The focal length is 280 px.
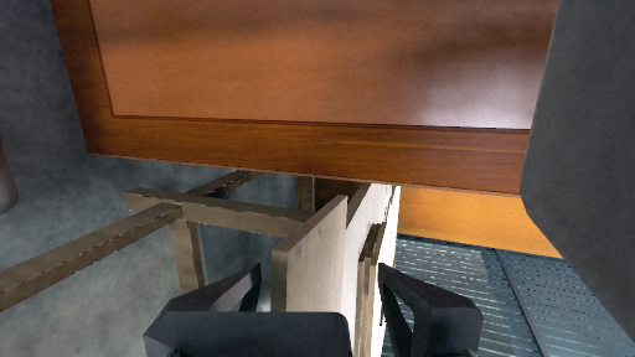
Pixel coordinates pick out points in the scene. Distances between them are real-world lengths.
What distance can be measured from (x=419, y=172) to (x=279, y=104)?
0.960 feet

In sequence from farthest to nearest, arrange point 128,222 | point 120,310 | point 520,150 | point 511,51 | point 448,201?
point 448,201 > point 120,310 > point 128,222 > point 520,150 > point 511,51

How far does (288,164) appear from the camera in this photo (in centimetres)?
57.8

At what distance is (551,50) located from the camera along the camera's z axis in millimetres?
81

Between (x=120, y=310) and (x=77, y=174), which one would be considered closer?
(x=77, y=174)

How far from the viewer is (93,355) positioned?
0.853 m

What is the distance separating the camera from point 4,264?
643 mm

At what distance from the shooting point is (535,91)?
40.7 centimetres

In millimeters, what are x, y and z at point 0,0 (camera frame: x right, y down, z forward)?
(-674, -379, 597)

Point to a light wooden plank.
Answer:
(359,327)

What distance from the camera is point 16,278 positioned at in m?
0.499

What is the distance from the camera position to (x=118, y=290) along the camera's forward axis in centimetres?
90.8

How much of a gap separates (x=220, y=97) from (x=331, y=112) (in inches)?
9.71

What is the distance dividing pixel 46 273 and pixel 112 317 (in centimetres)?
48.8

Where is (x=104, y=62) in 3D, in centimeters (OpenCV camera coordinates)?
(-50.8, -27.7, 67.1)

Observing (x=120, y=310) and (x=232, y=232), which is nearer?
(x=120, y=310)

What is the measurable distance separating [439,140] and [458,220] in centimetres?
164.8

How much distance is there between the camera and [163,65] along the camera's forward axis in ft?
2.020
